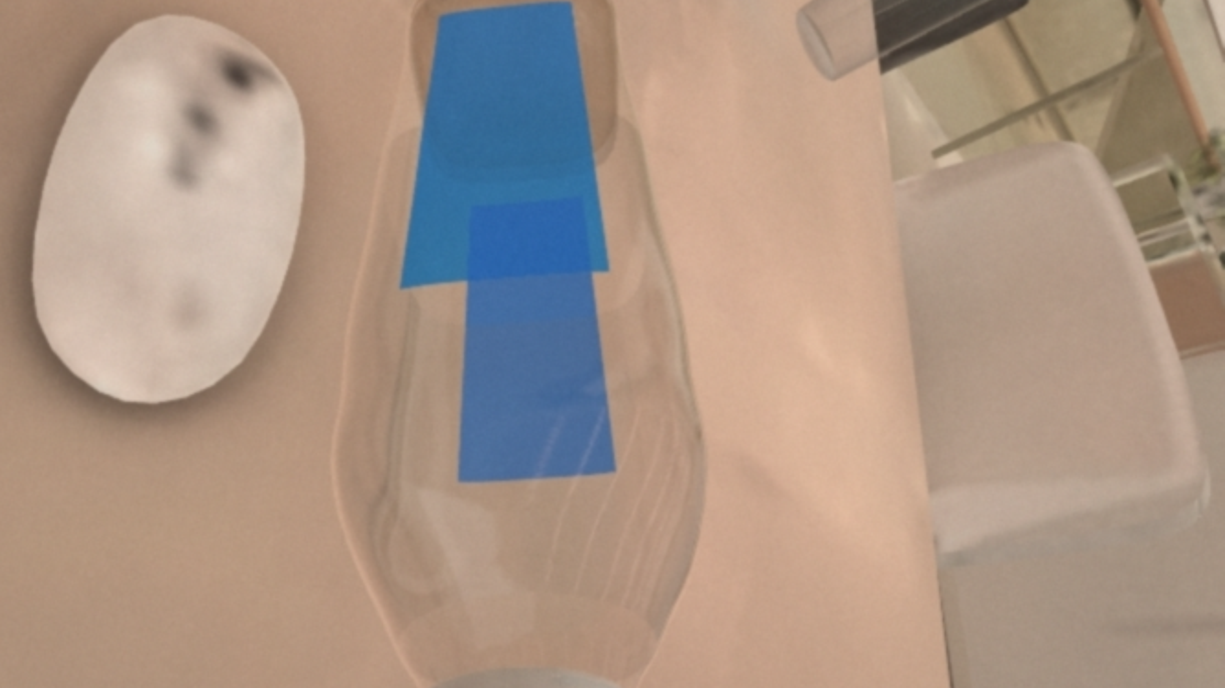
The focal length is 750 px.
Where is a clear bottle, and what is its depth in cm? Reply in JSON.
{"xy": [512, 347], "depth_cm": 10.7}
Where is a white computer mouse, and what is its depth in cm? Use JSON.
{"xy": [182, 195], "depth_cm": 18.6}
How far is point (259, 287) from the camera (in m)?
0.20
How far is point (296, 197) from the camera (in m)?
0.21
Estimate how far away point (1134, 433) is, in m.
0.64
